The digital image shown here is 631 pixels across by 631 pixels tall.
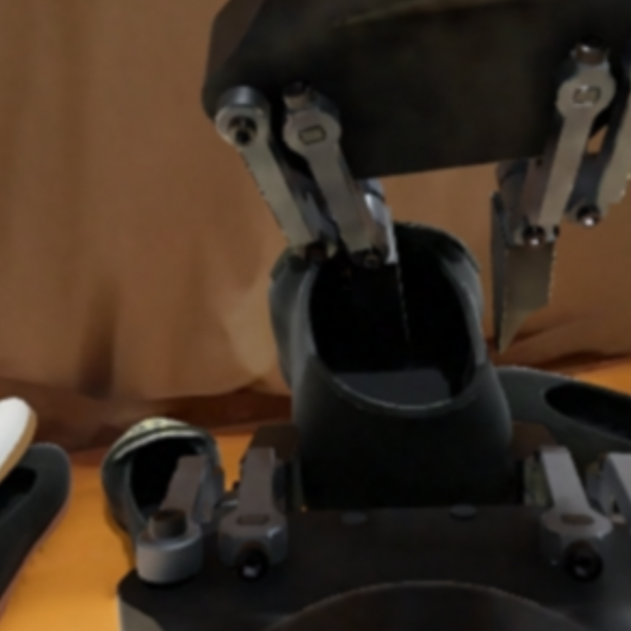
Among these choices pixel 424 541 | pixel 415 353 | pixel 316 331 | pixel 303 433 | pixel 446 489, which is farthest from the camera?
pixel 316 331

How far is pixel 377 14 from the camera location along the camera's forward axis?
123 mm

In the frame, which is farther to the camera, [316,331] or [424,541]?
[316,331]

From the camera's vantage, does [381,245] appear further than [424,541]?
Yes

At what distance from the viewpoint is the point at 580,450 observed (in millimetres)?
492

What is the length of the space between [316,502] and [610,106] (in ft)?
0.37

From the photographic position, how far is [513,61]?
13.6 centimetres

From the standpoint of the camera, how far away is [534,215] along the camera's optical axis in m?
0.16

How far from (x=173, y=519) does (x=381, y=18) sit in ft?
0.29

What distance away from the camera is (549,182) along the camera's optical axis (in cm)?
15.3

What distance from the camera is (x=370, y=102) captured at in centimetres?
14.4

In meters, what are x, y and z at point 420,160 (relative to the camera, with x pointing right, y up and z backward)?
(0.022, 0.033, -0.156)

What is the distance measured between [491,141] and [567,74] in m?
0.02

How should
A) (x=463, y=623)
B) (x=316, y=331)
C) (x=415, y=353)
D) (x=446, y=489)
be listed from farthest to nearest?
(x=316, y=331)
(x=415, y=353)
(x=446, y=489)
(x=463, y=623)

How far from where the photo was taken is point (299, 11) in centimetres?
12.9

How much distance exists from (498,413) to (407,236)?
113 millimetres

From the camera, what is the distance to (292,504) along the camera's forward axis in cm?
17.8

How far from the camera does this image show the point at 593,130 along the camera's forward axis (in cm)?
14.9

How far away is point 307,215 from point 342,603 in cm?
9.2

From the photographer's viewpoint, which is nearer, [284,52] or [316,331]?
[284,52]

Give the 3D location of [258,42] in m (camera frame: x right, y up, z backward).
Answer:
(-0.010, 0.050, -0.134)

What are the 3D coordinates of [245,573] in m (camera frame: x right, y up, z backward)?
(-0.010, -0.039, -0.117)

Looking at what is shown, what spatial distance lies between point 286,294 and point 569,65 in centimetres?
15.9
